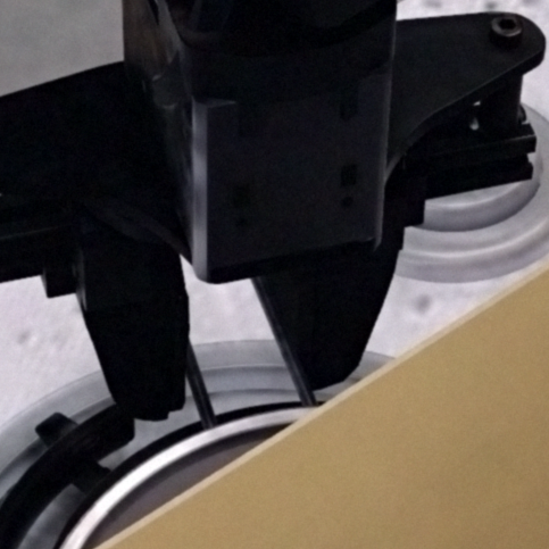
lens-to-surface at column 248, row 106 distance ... 37.1 cm
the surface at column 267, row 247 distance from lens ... 39.4 cm
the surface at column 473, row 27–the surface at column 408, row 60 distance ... 1.3 cm
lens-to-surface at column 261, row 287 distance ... 46.4 cm
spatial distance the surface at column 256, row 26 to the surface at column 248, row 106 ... 1.1 cm
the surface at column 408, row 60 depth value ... 42.5 cm
